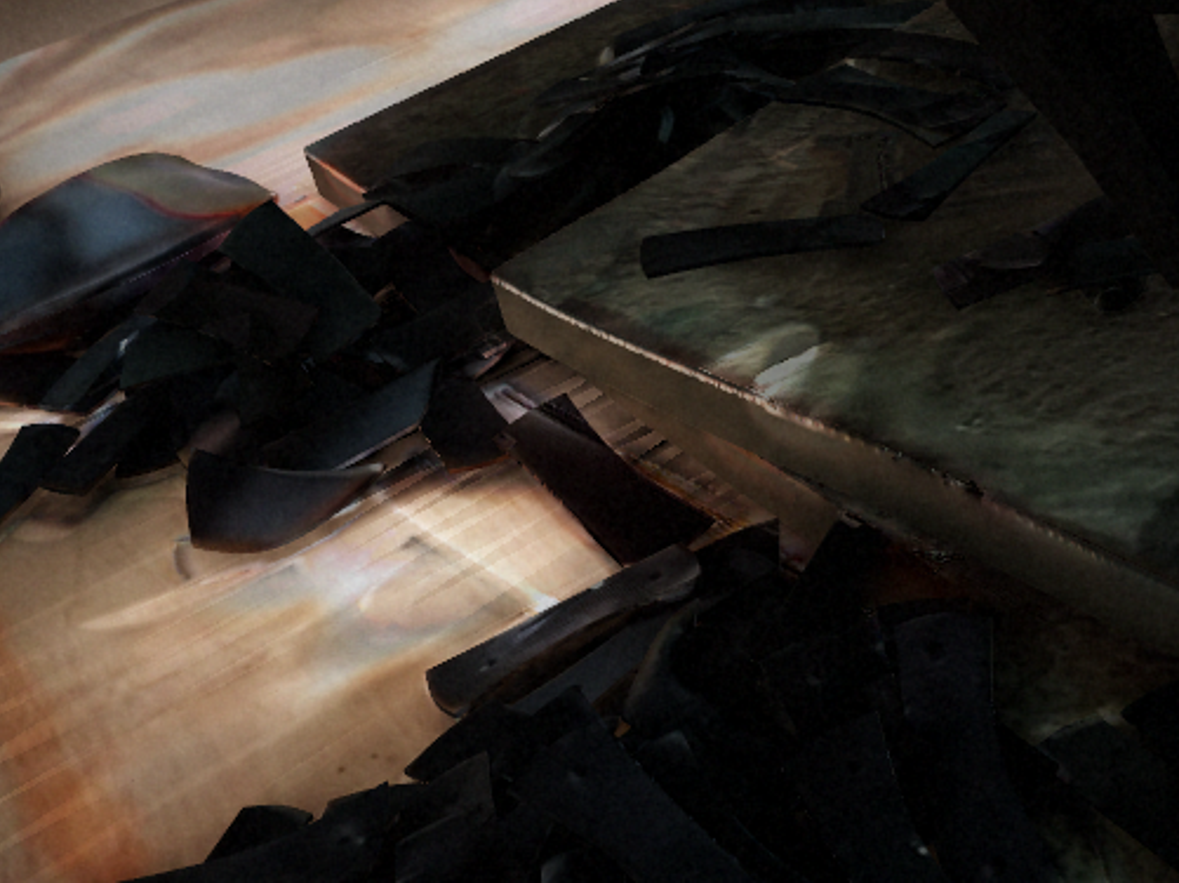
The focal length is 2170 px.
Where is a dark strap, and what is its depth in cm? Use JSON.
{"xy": [867, 839], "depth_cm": 34.6}
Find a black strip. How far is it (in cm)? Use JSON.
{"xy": [445, 203], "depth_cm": 55.9}
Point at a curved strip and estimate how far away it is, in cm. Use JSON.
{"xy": [1100, 267], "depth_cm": 40.1}
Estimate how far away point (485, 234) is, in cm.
55.4
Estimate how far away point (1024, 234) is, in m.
0.47
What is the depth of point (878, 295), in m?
0.47
